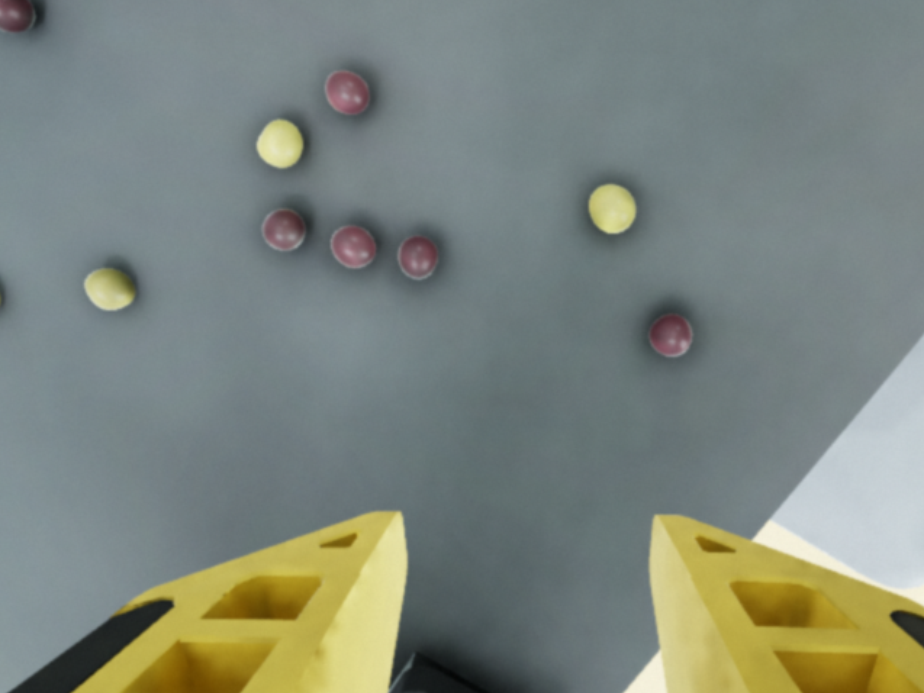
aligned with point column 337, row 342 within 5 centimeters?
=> Nope.
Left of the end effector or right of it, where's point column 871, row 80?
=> Right.
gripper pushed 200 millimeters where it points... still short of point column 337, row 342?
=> Nope.
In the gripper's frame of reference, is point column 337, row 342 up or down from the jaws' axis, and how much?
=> Down by 1.5 centimeters.
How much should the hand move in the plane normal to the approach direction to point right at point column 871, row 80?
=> Right by 10.6 centimeters / up by 7.5 centimeters.
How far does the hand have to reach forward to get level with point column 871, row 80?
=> Roughly 10.9 centimeters.
